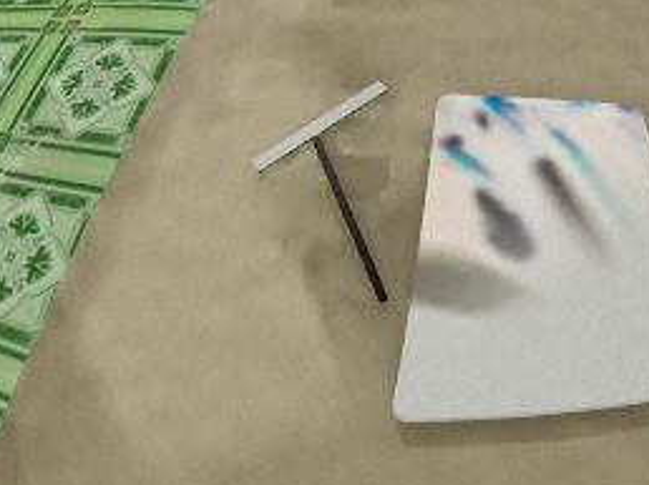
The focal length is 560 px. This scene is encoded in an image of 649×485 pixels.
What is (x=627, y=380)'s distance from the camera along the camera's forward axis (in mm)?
333

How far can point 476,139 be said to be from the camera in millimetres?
422

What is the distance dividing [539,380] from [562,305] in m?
0.055

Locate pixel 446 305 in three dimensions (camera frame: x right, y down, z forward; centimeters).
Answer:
(8.1, 4.3, 36.9)

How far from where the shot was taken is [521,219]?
1.280 feet

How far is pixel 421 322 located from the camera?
366mm

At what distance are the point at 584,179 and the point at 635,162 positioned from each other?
51mm

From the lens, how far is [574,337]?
0.350m

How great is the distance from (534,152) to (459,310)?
0.143 metres

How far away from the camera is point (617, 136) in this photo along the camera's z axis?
41.2 centimetres

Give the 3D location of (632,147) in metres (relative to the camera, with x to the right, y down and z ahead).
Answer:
(0.251, -0.070, 0.406)

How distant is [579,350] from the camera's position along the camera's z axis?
34.6cm

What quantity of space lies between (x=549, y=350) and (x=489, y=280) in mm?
64

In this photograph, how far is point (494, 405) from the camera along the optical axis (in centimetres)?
33.8

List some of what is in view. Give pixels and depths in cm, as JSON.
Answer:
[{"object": "light grey bar", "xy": [328, 119], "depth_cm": 46.2}]

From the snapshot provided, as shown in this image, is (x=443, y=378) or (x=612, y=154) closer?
(x=443, y=378)

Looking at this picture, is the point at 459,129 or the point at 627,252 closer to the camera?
the point at 627,252

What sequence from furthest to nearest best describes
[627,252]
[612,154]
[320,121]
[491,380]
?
[320,121], [612,154], [627,252], [491,380]
